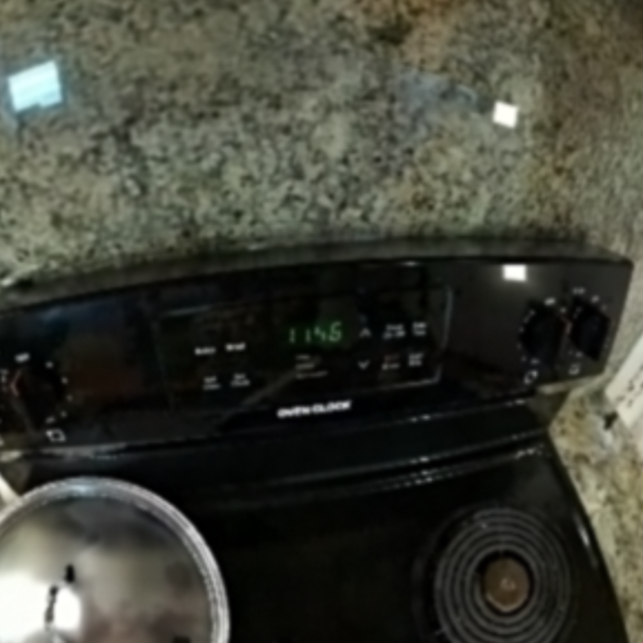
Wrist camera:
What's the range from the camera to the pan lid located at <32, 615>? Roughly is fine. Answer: Approximately 23 cm.
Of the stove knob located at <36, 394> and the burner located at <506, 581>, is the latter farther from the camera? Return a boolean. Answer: True
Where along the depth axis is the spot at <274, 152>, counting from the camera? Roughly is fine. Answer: The depth is 29 cm.
